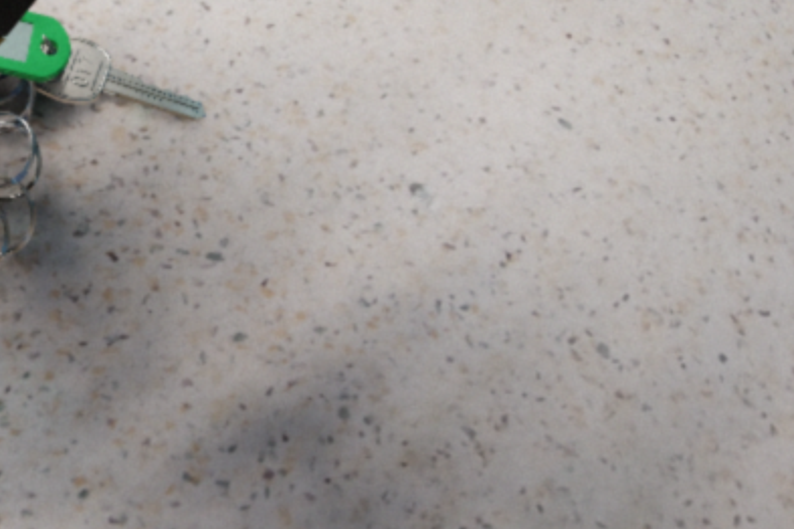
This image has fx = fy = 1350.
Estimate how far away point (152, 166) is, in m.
0.40
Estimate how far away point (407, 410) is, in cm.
37.2
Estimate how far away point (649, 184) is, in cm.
44.0
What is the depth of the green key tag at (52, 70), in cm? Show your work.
True span ~ 2.1 cm
Opposite edges: (45, 94), (66, 30)
Span in pixels = sqrt((66 - 45)**2 + (94 - 30)**2) = 67 px
Distance from the camera = focal length * true span / span in pixels = 1350 * 2.1 / 67 = 42.3 cm
